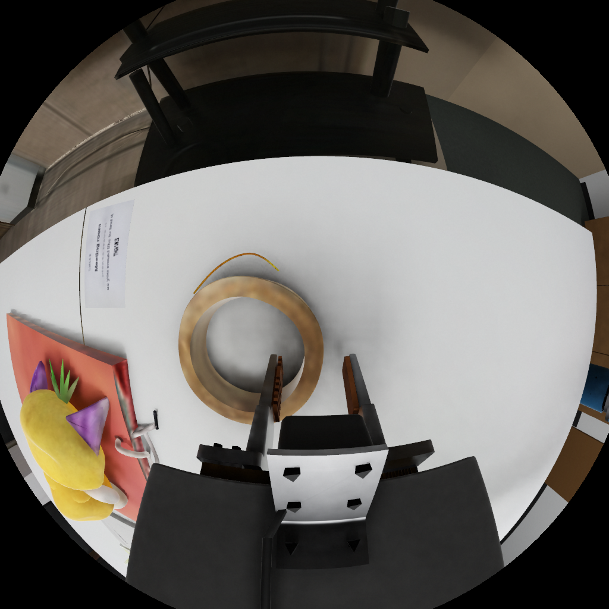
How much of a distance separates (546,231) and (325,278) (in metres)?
0.297

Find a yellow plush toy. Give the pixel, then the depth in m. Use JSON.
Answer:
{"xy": [77, 425], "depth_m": 0.114}

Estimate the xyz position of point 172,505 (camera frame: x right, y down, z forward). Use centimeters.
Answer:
(-4.5, 6.9, 4.6)

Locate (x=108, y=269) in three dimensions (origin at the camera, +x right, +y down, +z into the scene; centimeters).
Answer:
(-18.7, -3.3, 15.9)

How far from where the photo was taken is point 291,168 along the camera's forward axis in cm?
15.5

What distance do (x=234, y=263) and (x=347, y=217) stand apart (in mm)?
90

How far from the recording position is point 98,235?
15.7 cm

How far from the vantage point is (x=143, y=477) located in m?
0.155

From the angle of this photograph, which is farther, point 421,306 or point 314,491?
point 421,306

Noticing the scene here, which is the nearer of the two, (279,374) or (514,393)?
(279,374)

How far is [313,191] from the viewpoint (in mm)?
156

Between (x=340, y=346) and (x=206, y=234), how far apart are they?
0.132m

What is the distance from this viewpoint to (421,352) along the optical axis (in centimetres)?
16.3

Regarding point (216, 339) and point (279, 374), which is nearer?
point (279, 374)

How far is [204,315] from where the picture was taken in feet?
0.465

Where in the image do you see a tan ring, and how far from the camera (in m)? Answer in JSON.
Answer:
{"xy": [254, 288], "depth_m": 0.135}

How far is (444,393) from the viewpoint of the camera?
0.544 feet

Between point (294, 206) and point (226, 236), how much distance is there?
55 millimetres

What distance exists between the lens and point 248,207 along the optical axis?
0.157 metres
